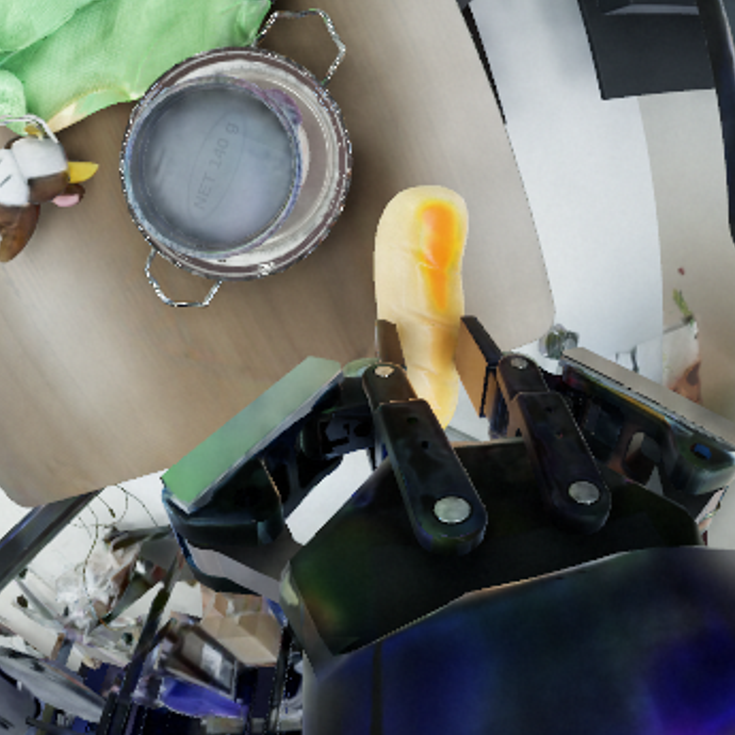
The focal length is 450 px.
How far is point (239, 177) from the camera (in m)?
0.15
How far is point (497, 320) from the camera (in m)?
0.24
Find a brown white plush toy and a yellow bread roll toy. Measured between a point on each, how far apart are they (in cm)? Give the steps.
Brown white plush toy: at (43, 165), depth: about 17.1 cm
Yellow bread roll toy: at (410, 265), depth: about 15.0 cm
Gap across the image: about 17.7 cm
Depth gap = 17.1 - 15.0 = 2.1 cm
Total distance = sqrt(gap across the image^2 + depth gap^2) = sqrt(17.7^2 + 2.1^2) = 17.8 cm
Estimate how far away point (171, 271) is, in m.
0.22
